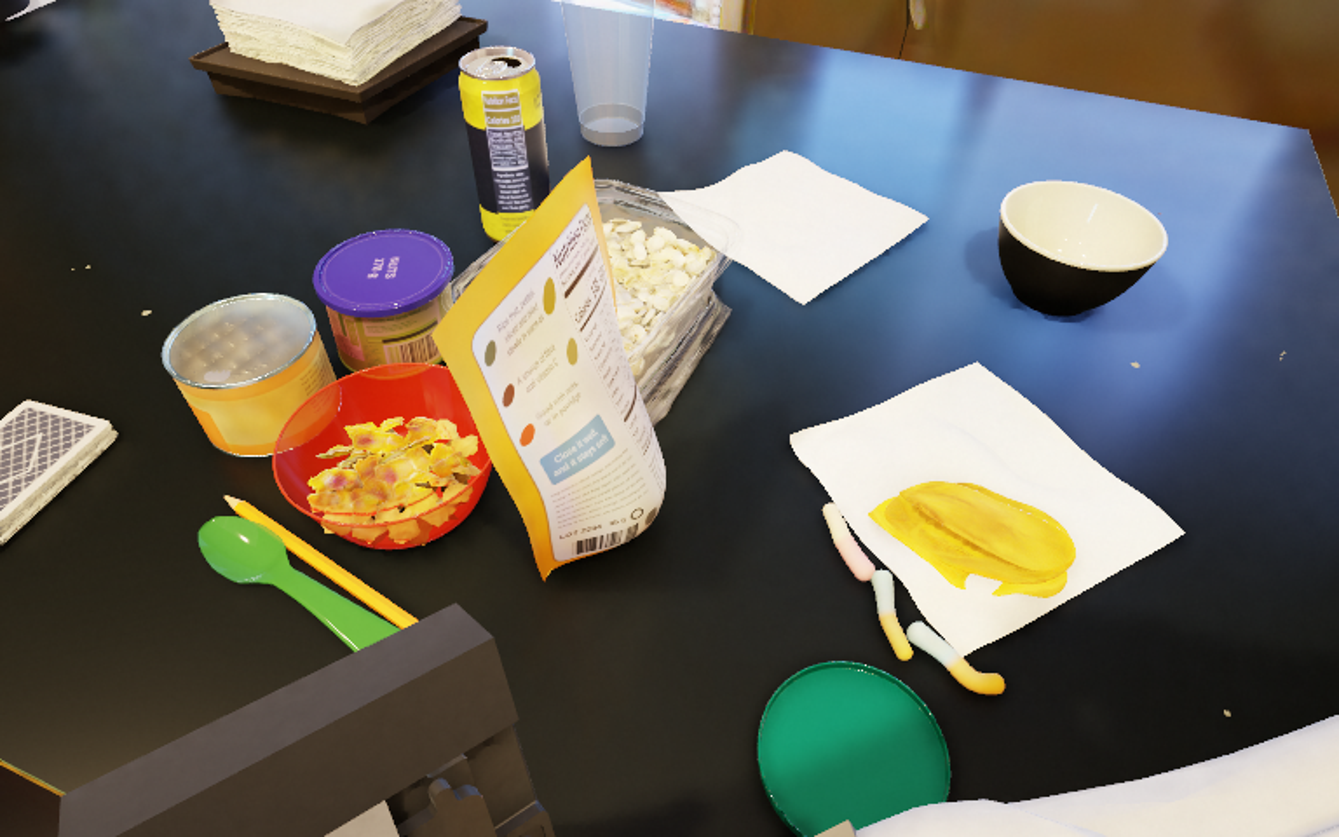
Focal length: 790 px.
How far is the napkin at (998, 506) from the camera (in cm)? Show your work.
Actual size ≈ 16.5 cm
Endpoints: (906, 391), (1072, 598)
Size in pixels = √((1072 - 906)² + (598 - 391)²) = 265 px
Depth = focal length × actual size / size in pixels = 790 × 16.5 / 265 = 49.2 cm
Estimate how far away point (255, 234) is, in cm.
64.9
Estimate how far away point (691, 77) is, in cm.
87.7
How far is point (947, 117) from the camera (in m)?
0.823
